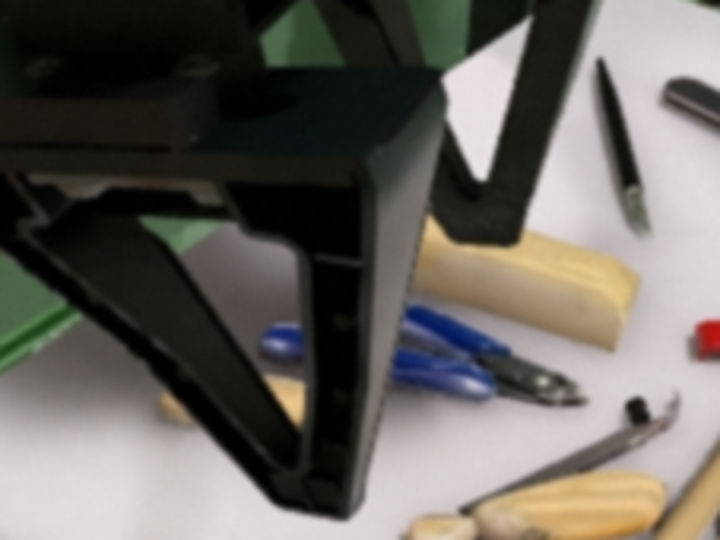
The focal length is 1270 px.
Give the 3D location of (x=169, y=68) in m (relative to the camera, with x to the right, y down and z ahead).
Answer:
(-0.021, -0.022, 0.140)

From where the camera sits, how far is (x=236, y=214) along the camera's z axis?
0.460 ft

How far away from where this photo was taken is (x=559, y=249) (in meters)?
0.492

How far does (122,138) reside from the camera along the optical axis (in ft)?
0.454

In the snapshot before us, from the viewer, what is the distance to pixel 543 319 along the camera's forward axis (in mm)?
490

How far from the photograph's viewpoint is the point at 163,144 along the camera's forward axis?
0.137m

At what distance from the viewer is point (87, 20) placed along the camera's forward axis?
14.3 centimetres

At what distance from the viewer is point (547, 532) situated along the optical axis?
403mm

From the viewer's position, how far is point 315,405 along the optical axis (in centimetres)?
17.4

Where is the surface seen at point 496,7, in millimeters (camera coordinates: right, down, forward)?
(86, -166, 838)
